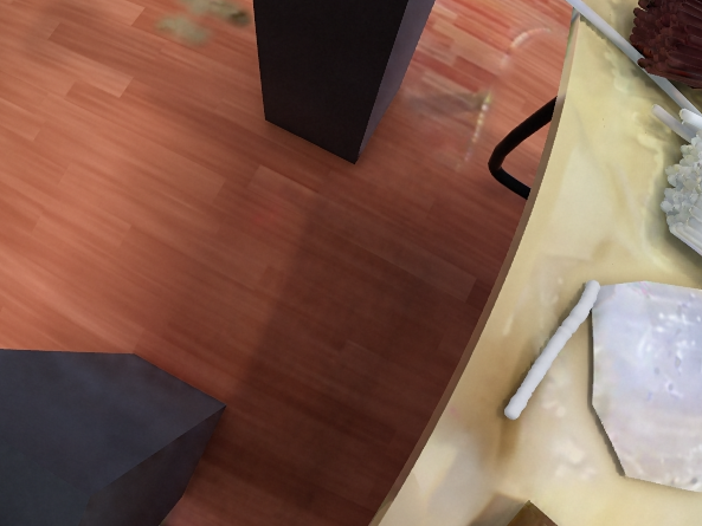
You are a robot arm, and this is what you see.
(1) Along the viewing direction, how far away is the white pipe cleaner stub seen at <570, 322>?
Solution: 22.2 centimeters
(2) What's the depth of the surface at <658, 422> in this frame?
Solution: 21.5 centimeters
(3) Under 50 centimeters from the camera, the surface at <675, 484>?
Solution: yes
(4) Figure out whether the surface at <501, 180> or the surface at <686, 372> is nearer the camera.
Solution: the surface at <686, 372>
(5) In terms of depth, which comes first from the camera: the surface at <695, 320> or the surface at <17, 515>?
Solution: the surface at <17, 515>
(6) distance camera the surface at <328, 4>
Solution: 42.2 centimeters
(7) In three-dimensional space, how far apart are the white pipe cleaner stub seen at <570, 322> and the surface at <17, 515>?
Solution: 26.3 centimeters
